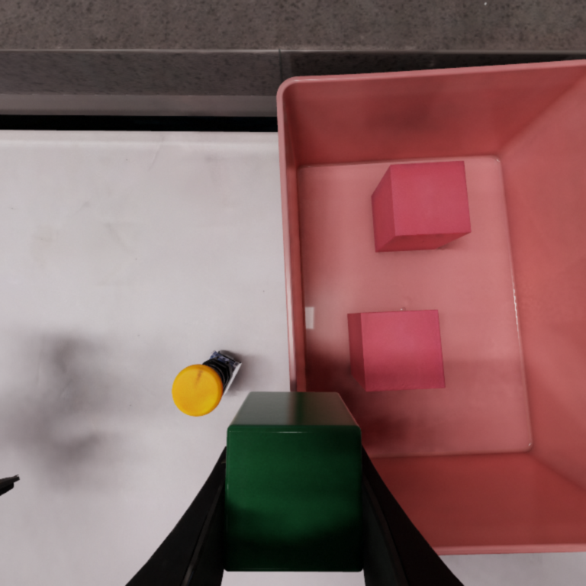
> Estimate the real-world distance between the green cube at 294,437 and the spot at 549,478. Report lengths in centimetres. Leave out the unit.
25.8
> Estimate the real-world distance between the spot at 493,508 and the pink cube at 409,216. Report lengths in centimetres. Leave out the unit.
21.9
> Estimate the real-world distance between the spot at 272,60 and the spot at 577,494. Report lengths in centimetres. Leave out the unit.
39.5
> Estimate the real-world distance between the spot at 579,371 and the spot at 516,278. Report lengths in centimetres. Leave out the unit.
9.3
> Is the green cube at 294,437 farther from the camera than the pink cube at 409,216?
no
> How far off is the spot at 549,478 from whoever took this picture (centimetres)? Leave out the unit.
22.0
